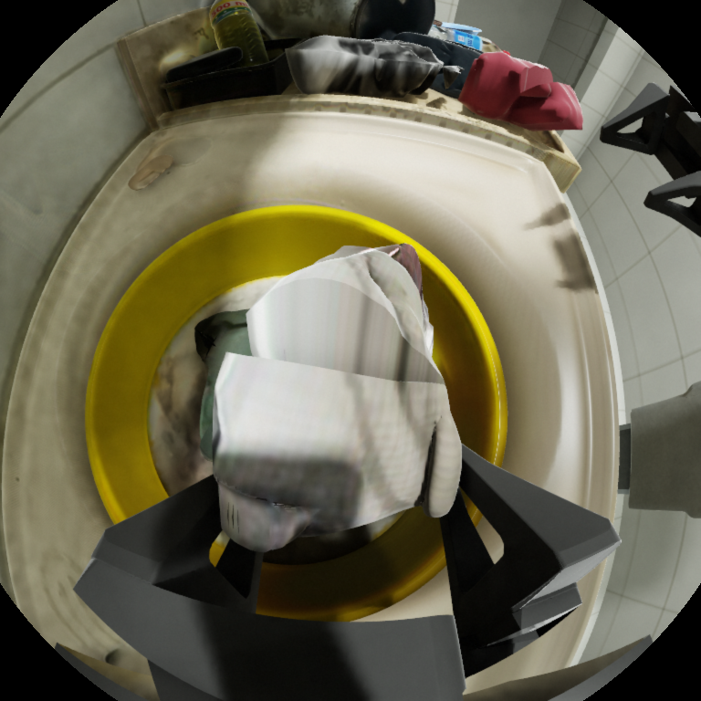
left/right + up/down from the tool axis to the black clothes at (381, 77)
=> Right by 3.3 centimetres / up by 26.0 centimetres
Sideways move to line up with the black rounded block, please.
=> Left by 14.6 centimetres
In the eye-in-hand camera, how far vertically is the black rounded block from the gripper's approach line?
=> Up by 31.9 centimetres
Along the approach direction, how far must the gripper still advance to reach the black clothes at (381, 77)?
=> 23.7 centimetres
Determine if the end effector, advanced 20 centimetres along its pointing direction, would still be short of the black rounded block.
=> Yes
